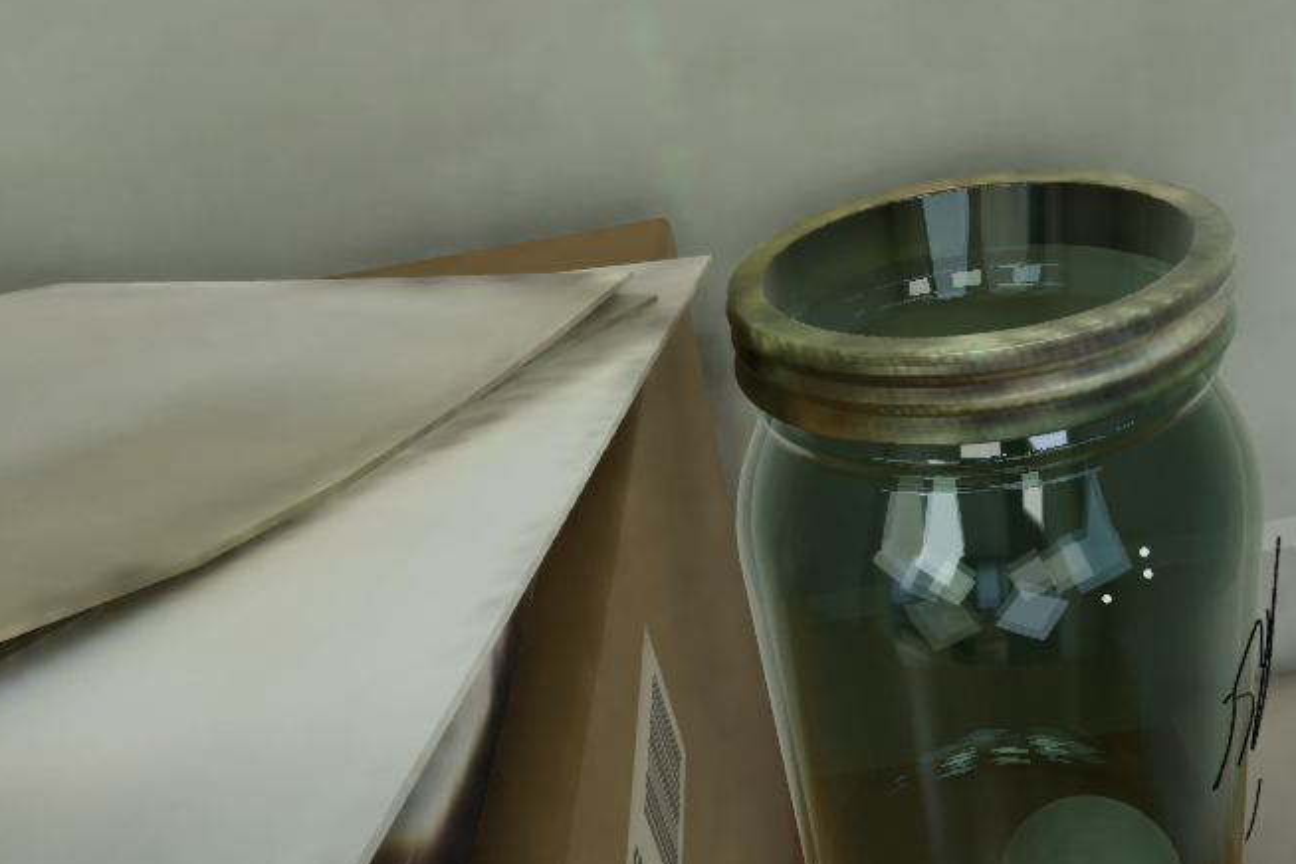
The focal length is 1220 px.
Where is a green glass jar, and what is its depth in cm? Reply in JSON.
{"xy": [912, 615], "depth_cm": 19.9}
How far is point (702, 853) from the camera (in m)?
0.17
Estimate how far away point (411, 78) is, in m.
0.25
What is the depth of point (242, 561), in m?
0.12
